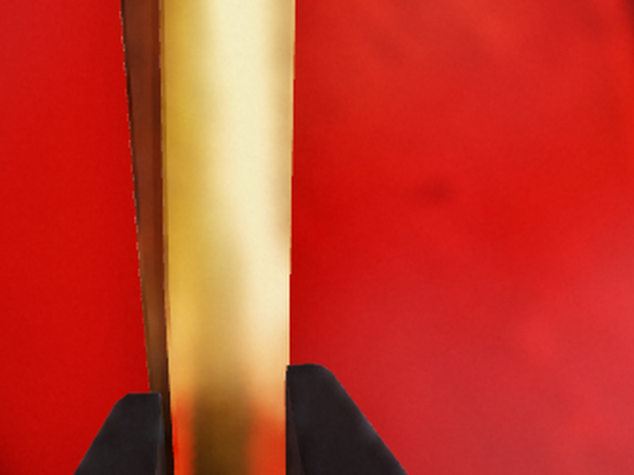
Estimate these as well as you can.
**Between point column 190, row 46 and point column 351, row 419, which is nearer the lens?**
point column 351, row 419

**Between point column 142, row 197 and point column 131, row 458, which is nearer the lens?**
point column 131, row 458

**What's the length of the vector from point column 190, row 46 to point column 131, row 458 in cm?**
3.7

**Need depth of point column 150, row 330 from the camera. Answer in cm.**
11.8

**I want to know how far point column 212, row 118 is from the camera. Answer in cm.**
12.0

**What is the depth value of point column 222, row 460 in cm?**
11.6

